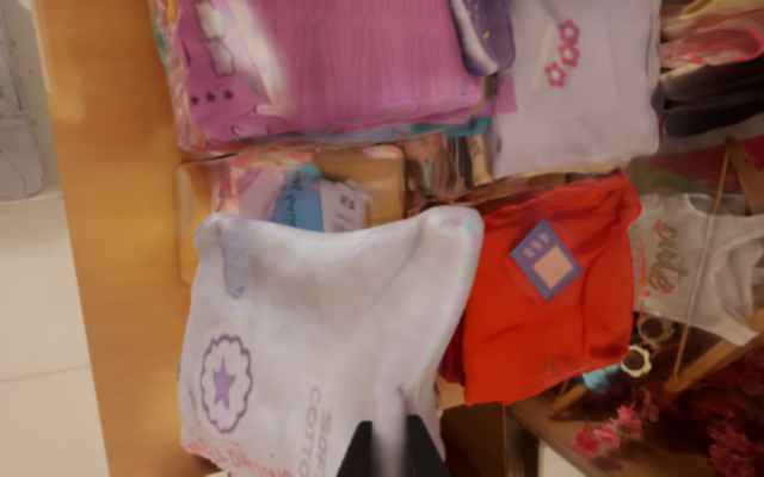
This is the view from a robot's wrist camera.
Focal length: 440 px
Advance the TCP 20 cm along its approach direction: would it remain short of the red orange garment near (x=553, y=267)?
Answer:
yes
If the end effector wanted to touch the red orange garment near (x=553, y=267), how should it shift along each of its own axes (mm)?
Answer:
right by 170 mm, then down by 128 mm, then forward by 300 mm
